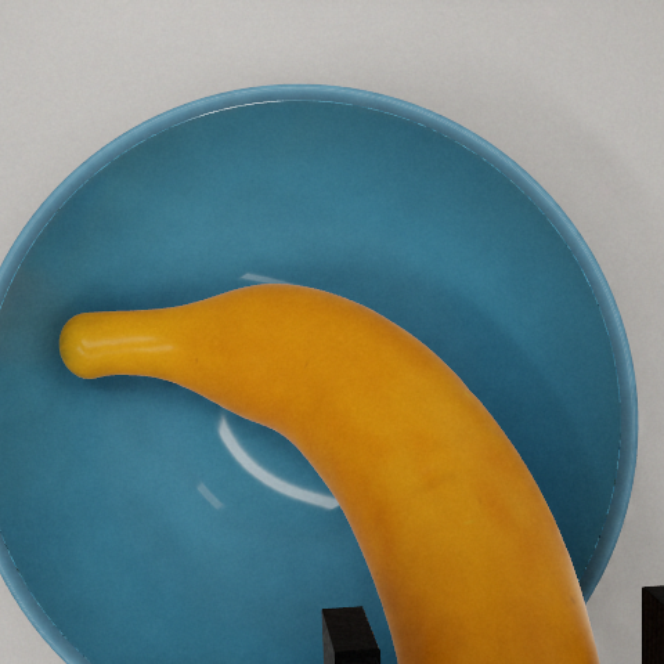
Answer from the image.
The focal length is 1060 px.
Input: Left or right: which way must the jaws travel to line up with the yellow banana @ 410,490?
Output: left
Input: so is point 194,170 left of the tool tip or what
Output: yes
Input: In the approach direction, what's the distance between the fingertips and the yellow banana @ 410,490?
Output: 0.6 inches
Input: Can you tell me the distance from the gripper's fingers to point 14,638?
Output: 6.1 inches
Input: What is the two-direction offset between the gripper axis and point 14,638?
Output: left 4.4 inches and down 1.6 inches
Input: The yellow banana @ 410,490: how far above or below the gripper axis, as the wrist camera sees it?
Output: up 1.0 inches
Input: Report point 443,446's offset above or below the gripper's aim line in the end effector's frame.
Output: up 1.3 inches
